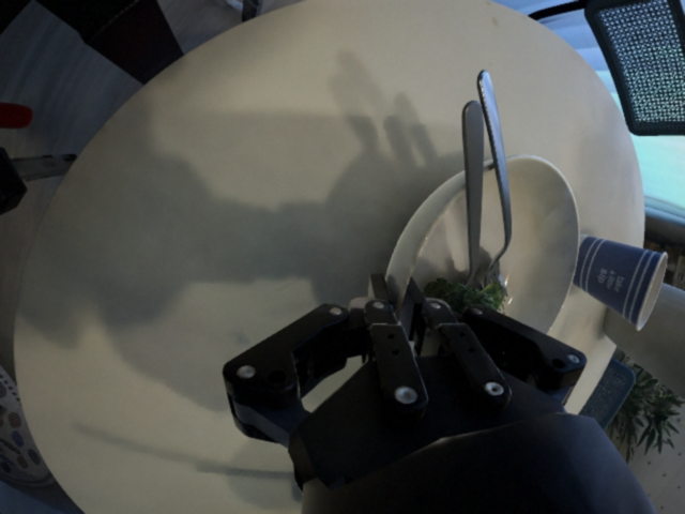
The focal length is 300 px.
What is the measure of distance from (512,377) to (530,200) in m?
0.167

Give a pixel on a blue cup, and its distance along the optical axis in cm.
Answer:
(610, 273), 22.3 cm

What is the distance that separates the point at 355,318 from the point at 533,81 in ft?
0.810

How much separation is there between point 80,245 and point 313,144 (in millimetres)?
149

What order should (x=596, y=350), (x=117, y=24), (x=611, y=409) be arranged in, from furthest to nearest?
1. (x=611, y=409)
2. (x=596, y=350)
3. (x=117, y=24)

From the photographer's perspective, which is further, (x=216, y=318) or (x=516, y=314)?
(x=516, y=314)

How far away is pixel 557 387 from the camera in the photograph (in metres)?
0.079

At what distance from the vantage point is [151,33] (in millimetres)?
230

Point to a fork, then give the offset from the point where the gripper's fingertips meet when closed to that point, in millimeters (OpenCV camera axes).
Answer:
(499, 152), offset (48, -68, -48)

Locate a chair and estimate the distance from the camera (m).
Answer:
[612,61], 0.425 m

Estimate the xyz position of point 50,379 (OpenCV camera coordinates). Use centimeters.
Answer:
(-22.1, 9.3, 13.8)

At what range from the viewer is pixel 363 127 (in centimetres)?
16.4

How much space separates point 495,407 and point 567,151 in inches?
11.40

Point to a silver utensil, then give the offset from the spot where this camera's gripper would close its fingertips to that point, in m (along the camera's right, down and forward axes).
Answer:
[476,152], offset (0.033, -0.065, -0.053)

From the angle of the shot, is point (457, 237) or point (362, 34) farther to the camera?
point (457, 237)

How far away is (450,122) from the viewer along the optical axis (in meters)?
0.180

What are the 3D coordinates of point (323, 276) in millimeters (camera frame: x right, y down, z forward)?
(-12, 12, 186)

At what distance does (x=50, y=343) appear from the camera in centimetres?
13.3

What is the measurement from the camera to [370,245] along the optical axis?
0.625 feet

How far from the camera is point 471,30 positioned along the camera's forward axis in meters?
0.162

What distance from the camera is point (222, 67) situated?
0.418 feet
